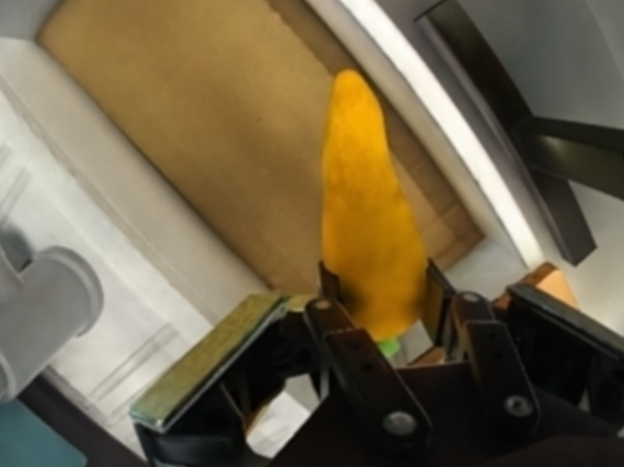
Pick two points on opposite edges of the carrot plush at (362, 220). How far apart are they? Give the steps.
Actual span ≈ 8.9 cm
Edge pixels: (328, 109), (398, 334)
Apparent span = √((398 − 328)² + (334 − 109)²) = 236 px
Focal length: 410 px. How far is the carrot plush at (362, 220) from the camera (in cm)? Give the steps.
Distance = focal length × actual span / apparent span = 410 × 8.9 / 236 = 15.5 cm
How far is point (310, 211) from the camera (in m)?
0.28
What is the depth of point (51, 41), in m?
0.23
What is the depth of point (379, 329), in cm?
15.2
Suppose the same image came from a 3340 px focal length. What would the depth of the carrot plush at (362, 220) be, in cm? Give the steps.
Distance = focal length × actual span / apparent span = 3340 × 8.9 / 236 = 126.0 cm
